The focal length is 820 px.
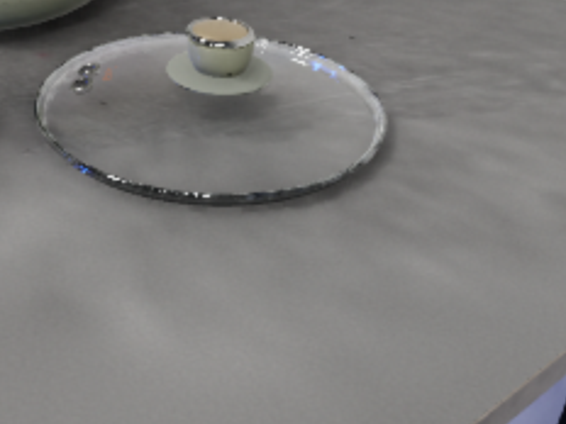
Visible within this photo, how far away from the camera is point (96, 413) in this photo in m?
0.36

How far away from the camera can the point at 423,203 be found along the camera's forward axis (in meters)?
0.52

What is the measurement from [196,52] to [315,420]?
0.27 metres

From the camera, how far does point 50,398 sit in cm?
37.0

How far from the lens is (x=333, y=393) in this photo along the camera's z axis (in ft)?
1.25

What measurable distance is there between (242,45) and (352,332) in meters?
0.22

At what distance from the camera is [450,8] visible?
807mm

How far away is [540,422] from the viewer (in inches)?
43.83

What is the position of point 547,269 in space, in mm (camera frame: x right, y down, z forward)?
(154, 33, 468)

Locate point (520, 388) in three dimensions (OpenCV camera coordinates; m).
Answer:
(0.115, 0.086, 0.390)

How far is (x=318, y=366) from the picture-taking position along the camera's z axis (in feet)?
1.29

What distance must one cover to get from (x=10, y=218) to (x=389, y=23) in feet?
1.38

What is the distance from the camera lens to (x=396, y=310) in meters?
0.43

